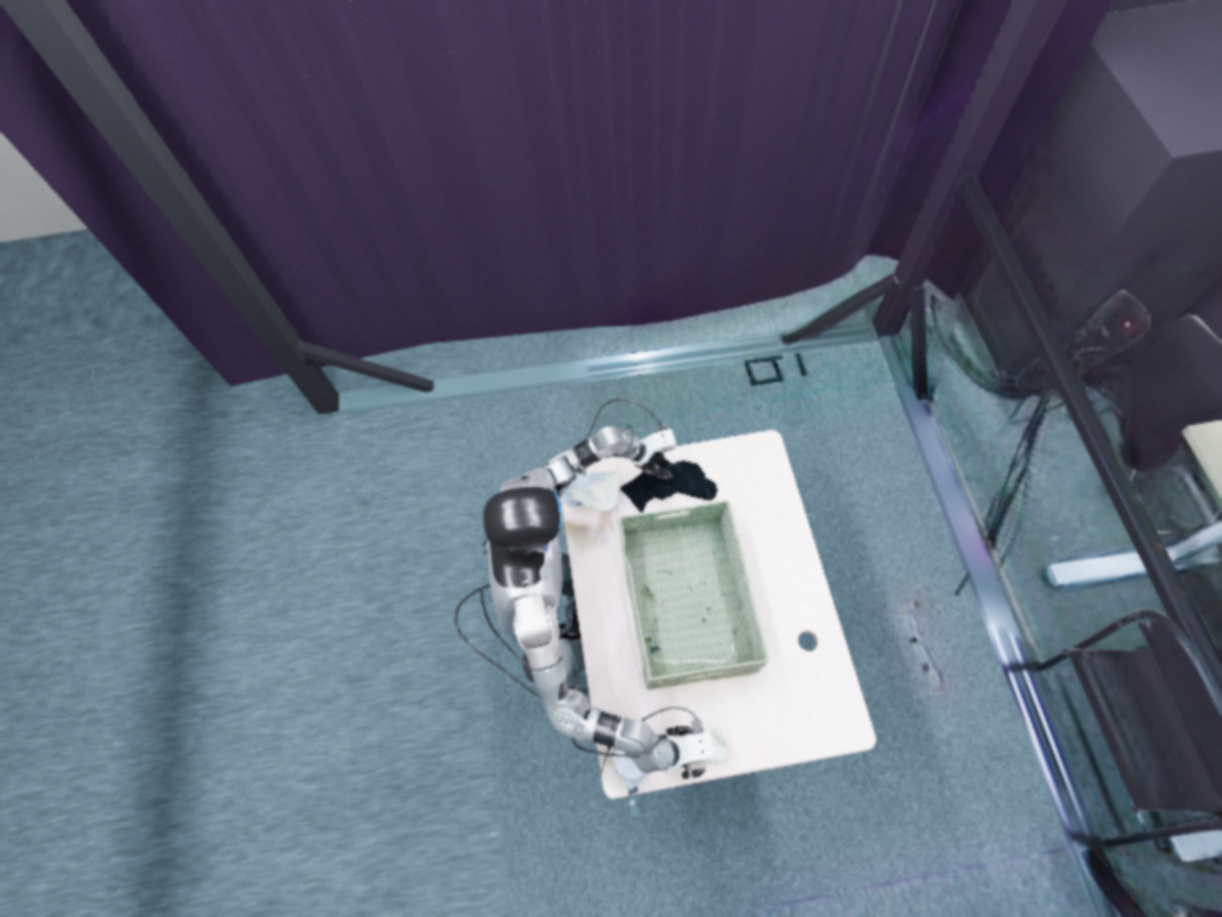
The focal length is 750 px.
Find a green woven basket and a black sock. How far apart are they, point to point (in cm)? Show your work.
Green woven basket: at (669, 593), depth ≈ 178.8 cm
Black sock: at (683, 475), depth ≈ 190.1 cm
Gap across the image ≈ 28.2 cm
Depth gap = 190.1 − 178.8 = 11.3 cm
Distance = √(gap across the image² + depth gap²) = √(28.2² + 11.3²) = 30.4 cm
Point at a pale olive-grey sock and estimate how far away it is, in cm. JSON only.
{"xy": [602, 502], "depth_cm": 189.0}
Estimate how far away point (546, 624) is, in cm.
141.7
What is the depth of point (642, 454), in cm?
179.7
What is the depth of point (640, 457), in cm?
179.9
